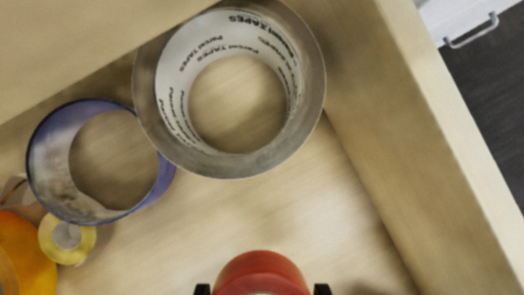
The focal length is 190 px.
TCP correction for the blue tape roll at [52, 195] - Left: 0.140m, up: 0.041m.
camera range to the blue tape roll at [52, 195] - 0.130m.
gripper-frame in-plane gripper move to the clear tape roll at [173, 56] - Left: 0.050m, up: 0.127m.
the clear tape roll at [173, 56] camera distance - 0.111m.
